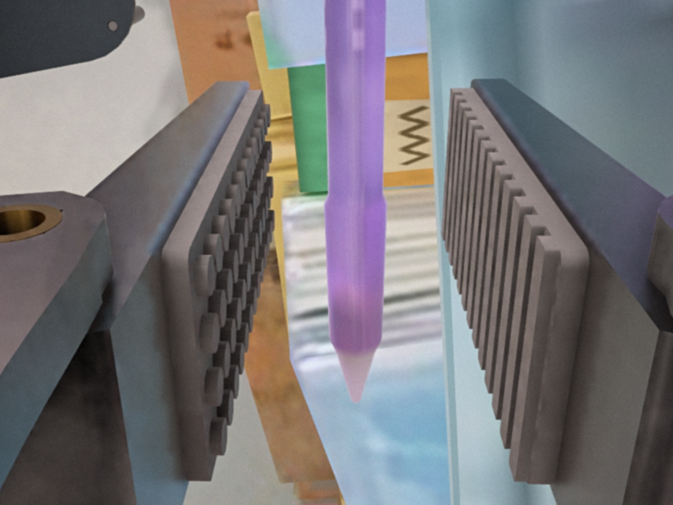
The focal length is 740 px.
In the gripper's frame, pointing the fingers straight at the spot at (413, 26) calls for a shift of 0.037 m right and 0.026 m down.
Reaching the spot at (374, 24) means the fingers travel 0.002 m right, 0.017 m up and 0.021 m forward.
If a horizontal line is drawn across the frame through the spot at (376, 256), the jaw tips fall above it.
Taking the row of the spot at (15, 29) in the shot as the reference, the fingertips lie below it.
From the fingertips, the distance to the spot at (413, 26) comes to 0.330 m.
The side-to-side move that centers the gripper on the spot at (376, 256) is 0.004 m right.
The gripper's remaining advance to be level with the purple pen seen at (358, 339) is 0.020 m.
